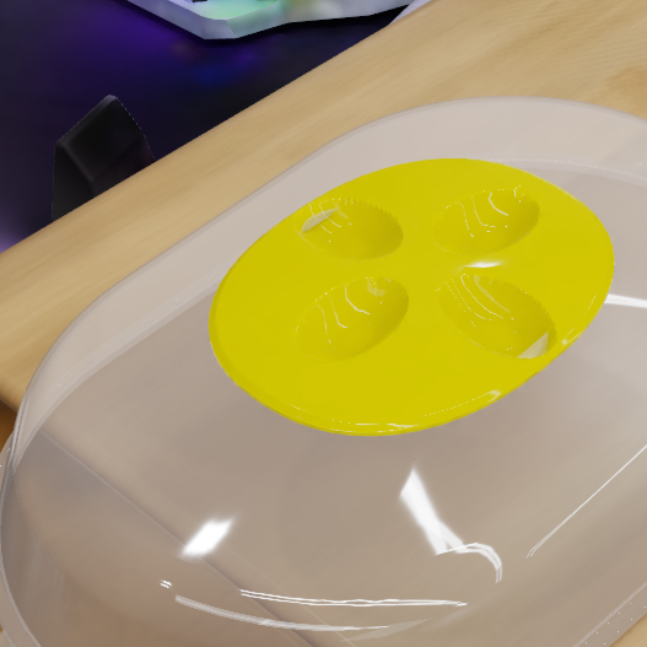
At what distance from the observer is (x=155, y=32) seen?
0.956 meters

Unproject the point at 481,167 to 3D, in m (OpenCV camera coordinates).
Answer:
(0.041, -0.041, 0.629)

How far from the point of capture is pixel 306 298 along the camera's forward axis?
23.30 inches

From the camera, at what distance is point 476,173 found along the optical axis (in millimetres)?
627

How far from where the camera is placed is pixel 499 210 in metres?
0.620

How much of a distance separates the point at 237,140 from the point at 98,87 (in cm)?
21.3

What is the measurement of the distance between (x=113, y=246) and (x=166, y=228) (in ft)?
0.054

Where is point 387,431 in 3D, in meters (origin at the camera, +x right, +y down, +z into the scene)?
(0.015, 0.025, 0.562)

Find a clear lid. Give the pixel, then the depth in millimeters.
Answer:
(408, 527), 548 millimeters

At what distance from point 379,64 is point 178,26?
22.2cm

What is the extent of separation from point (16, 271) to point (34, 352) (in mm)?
36

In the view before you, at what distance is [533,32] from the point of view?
76.2cm

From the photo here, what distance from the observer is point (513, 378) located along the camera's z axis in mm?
571

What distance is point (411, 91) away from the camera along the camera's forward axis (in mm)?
742

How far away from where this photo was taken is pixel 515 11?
77.1cm
